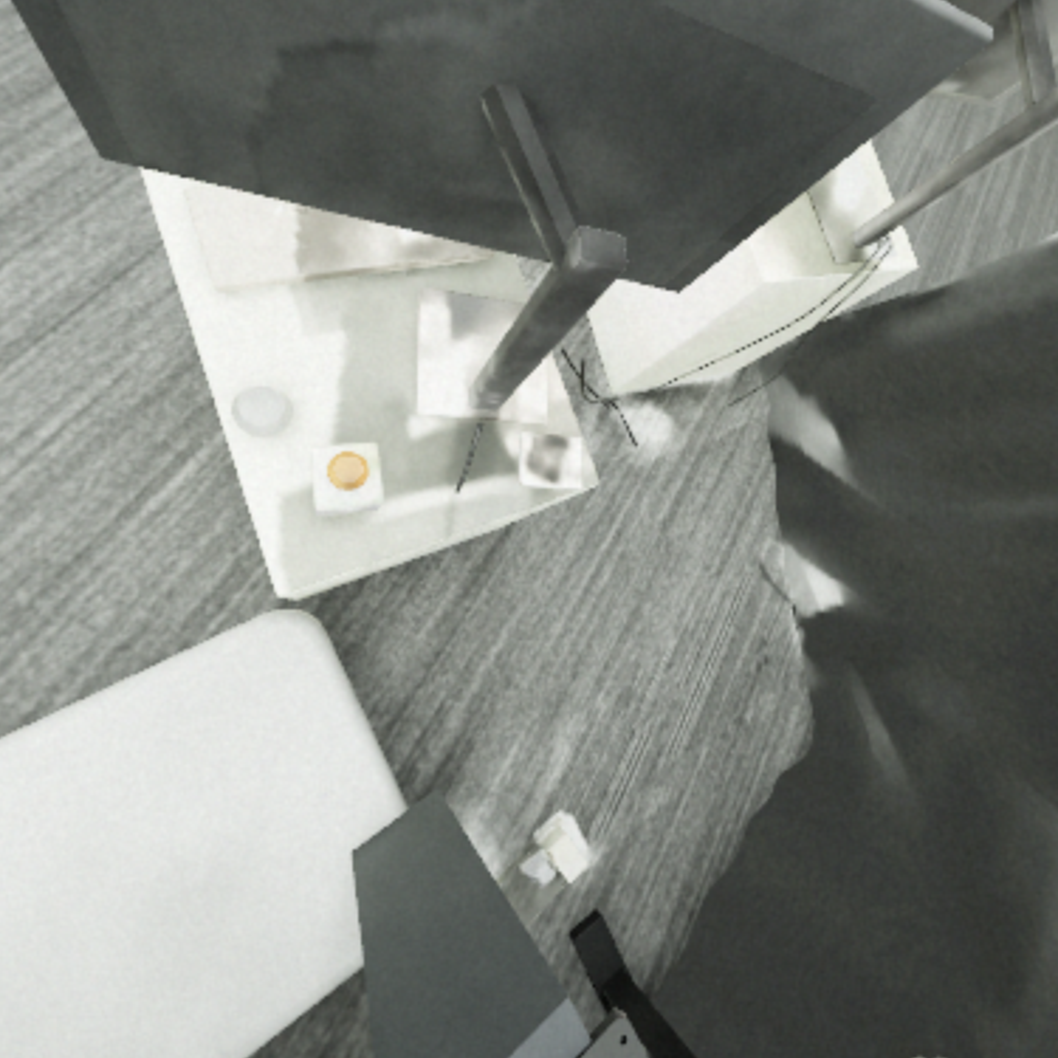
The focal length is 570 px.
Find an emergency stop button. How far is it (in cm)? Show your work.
Location: (337, 483)
Edge pixels: (313, 482), (380, 475)
Size in the image = √((380 − 313)² + (482 − 475)²) = 67 px
Actual size ≈ 6.6 cm
Distance = focal length × actual size / size in the image = 570 × 6.6 / 67 = 56.1 cm
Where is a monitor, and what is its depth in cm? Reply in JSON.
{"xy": [503, 29], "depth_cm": 36.5}
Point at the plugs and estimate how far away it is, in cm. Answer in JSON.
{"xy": [534, 890], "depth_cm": 108.4}
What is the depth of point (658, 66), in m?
0.393
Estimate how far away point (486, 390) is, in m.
0.649
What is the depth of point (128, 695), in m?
0.762
